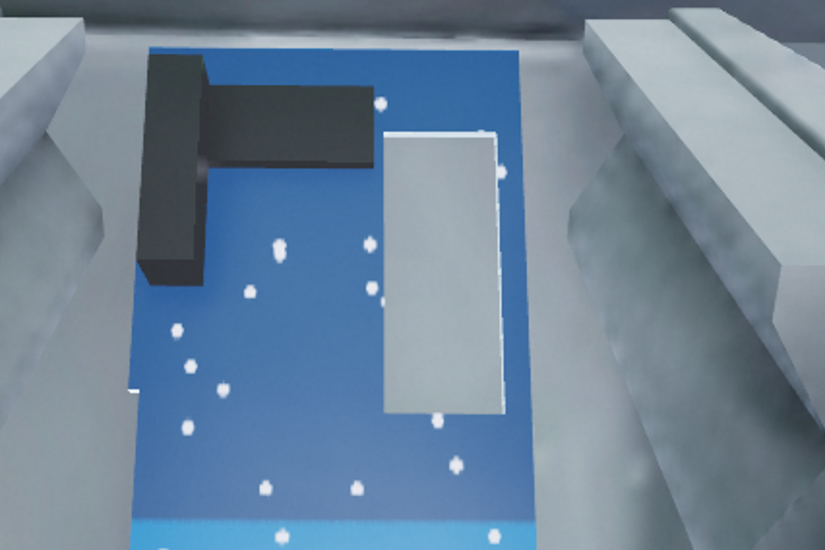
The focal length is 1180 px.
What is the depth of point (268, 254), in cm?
11.2
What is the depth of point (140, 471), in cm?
10.6
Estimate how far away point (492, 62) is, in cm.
11.8
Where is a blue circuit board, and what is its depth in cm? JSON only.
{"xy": [252, 299], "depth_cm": 11.1}
